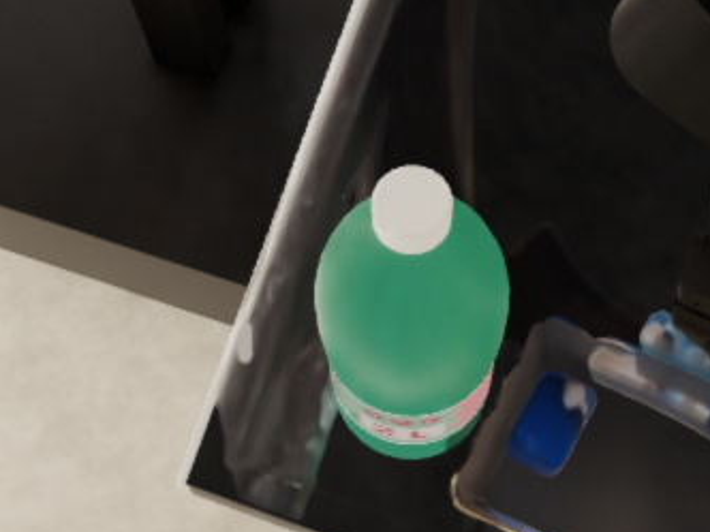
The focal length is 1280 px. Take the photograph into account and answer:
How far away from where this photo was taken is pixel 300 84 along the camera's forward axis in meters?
1.524

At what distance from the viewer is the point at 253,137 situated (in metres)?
1.504

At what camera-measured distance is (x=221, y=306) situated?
1.570m

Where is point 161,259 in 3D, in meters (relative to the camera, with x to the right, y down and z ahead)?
(-0.223, -0.008, 1.463)

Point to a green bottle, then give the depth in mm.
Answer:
(418, 385), 565 mm

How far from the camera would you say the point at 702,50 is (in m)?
0.476

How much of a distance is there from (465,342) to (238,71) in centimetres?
104.3

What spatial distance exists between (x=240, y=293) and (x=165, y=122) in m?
0.226

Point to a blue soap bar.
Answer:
(531,434)

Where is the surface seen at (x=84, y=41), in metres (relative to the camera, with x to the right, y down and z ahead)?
(-0.332, -0.276, 1.557)

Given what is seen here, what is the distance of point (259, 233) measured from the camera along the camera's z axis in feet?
4.800

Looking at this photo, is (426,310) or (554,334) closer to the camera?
(426,310)

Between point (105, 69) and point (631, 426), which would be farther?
point (105, 69)

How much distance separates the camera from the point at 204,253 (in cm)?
145.8

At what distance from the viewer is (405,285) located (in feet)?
1.668

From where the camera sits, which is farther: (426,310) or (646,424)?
(646,424)

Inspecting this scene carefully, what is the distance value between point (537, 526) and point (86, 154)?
0.930 m

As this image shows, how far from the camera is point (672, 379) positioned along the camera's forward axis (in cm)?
68.7

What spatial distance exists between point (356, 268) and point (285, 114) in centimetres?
101.2
